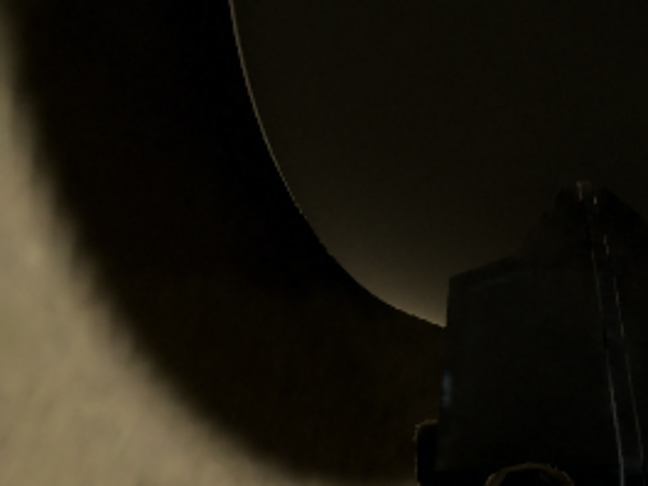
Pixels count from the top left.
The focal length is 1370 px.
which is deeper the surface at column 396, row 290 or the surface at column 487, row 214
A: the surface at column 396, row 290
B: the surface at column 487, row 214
A
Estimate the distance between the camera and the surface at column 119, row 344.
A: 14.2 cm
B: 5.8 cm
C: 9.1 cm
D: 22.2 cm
D
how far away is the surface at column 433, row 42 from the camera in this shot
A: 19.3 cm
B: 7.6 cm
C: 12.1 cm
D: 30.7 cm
A
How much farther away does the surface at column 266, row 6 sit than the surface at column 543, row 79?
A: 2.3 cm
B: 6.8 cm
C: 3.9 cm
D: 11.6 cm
C
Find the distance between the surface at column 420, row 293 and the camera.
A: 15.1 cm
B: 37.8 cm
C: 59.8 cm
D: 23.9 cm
D
